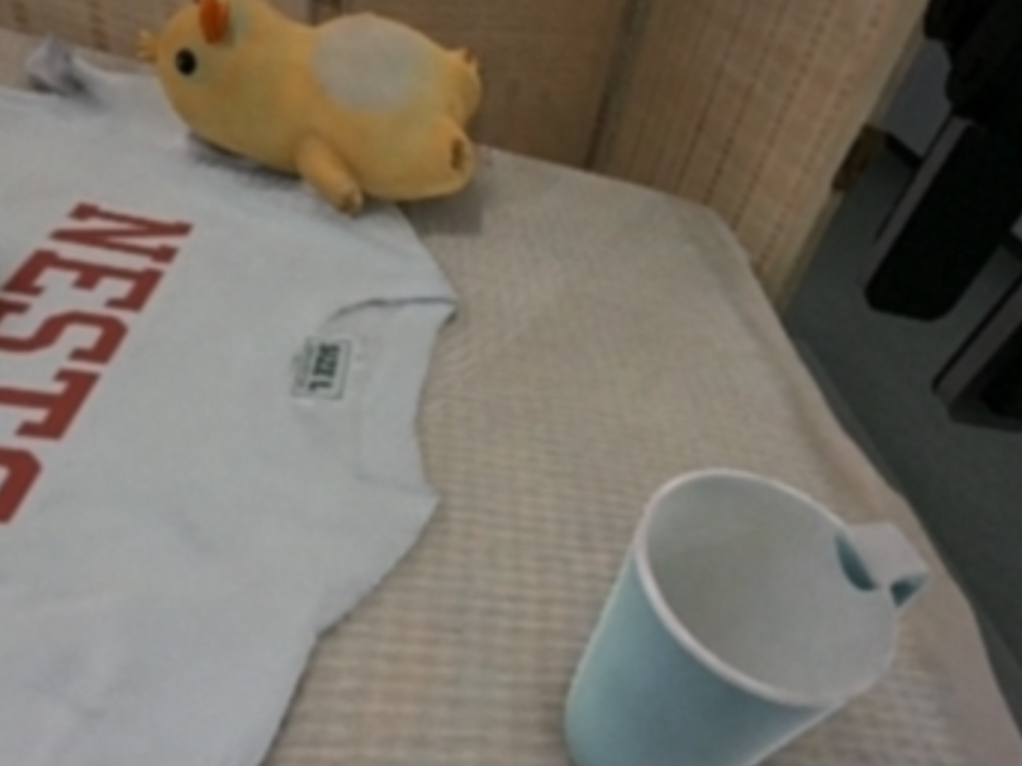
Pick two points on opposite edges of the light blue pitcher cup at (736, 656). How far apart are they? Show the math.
Physical size: about 6.9 cm
Opposite edges: (608, 604), (848, 702)
Apparent size = sqrt((848 - 608)^2 + (702 - 604)^2) = 259 px
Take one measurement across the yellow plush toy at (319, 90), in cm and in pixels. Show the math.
Physical size: about 10.6 cm
Opposite edges: (290, 172), (347, 15)
Apparent size = sqrt((347 - 290)^2 + (172 - 15)^2) = 167 px
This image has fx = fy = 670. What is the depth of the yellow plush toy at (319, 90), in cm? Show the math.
Depth = focal length * physical size / apparent size = 670 * 10.6 / 167 = 42.5 cm
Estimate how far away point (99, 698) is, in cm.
21.4
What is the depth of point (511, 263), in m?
0.489
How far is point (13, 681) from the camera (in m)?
0.210
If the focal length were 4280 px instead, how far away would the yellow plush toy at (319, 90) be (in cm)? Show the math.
Depth = focal length * physical size / apparent size = 4280 * 10.6 / 167 = 271.7 cm
